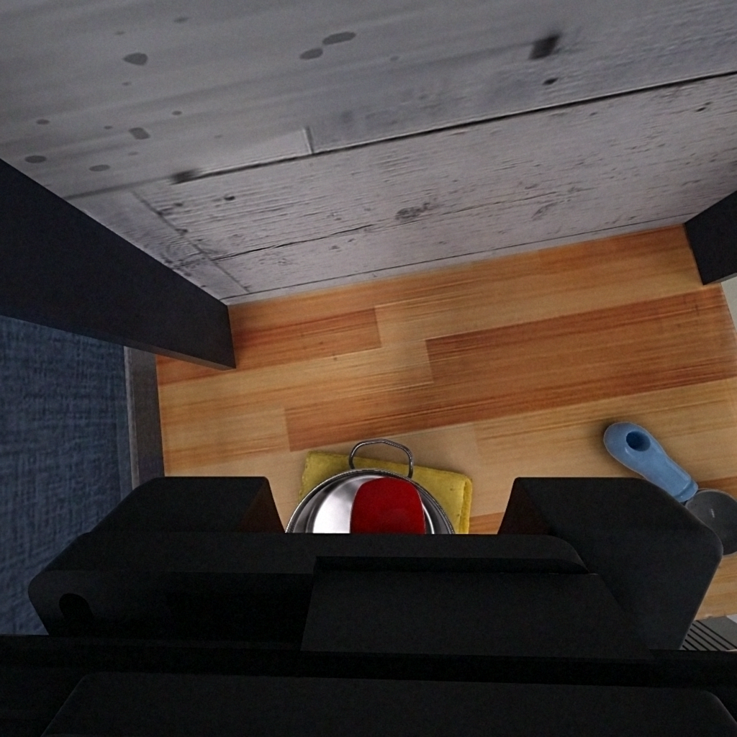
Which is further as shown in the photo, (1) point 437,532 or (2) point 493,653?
(1) point 437,532

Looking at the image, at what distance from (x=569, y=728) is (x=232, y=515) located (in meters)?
0.037

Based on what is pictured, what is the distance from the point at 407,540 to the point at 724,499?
0.270 meters

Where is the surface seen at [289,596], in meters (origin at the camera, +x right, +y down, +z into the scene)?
(-0.009, 0.026, 0.037)

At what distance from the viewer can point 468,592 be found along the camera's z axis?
0.032 meters

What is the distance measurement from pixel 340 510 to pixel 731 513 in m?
0.236

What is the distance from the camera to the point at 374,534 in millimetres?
37

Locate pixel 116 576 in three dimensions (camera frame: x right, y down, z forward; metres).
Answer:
(-0.026, 0.022, 0.034)

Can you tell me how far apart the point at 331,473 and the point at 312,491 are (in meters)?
0.031

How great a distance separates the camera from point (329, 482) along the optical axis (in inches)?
7.37

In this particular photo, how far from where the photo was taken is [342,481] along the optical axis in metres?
0.212

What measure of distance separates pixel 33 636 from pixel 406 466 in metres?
0.195

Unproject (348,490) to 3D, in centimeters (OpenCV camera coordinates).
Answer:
(-1.3, 8.0, 21.2)

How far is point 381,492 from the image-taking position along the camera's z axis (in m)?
0.136

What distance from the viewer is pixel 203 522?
0.040 meters

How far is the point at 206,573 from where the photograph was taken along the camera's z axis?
33mm

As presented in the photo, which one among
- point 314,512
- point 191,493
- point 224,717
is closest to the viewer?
point 224,717

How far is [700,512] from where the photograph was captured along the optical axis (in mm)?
203

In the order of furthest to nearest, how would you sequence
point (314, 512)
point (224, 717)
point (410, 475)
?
point (314, 512) > point (410, 475) > point (224, 717)

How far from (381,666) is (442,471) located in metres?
0.197

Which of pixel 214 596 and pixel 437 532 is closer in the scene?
pixel 214 596

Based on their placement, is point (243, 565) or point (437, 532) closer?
point (243, 565)

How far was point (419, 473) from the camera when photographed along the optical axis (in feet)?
0.695
